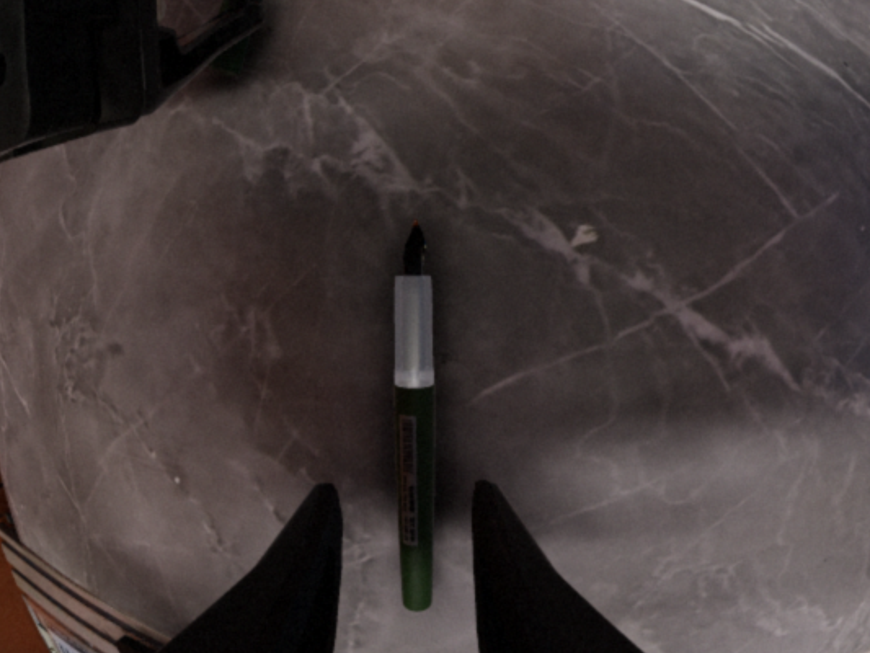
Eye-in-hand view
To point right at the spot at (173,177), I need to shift 9.4cm left and 5.9cm up.
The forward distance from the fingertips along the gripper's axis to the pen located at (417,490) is 1.9cm.
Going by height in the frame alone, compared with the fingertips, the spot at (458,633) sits lower.
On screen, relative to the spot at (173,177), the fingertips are lower.
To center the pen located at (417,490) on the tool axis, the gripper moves 0.3cm right and 1.7cm down.
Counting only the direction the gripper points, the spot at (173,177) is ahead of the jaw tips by 10.0cm.
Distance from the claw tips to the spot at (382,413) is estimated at 4.3cm.
